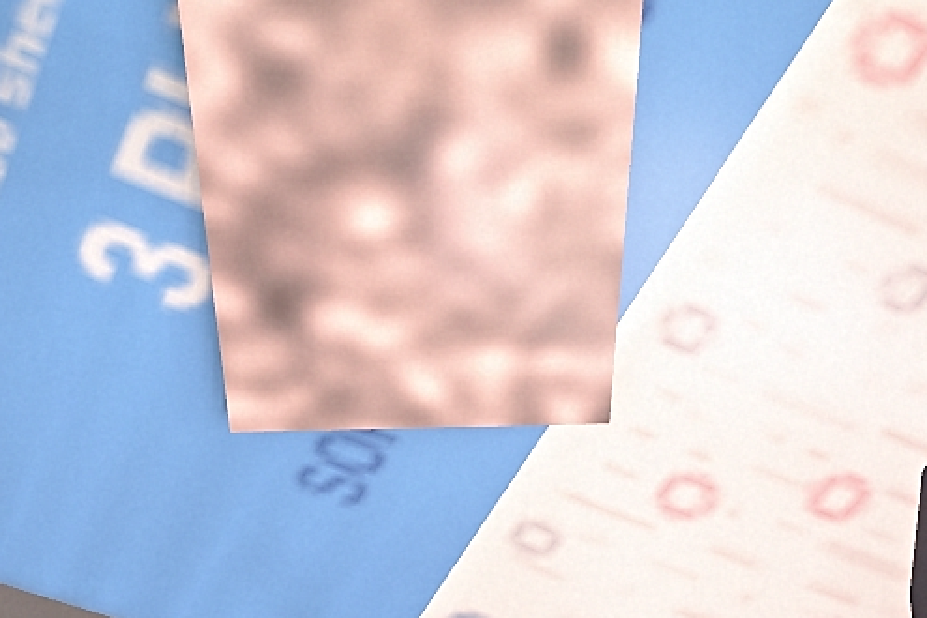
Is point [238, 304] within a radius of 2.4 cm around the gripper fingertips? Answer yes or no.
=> No
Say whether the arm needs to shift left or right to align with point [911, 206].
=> The answer is right.
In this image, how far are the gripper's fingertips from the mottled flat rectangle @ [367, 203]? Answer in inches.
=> Around 2.0 in to the mottled flat rectangle @ [367, 203].
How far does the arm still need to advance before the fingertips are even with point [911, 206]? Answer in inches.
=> Point [911, 206]: 2.1 in.
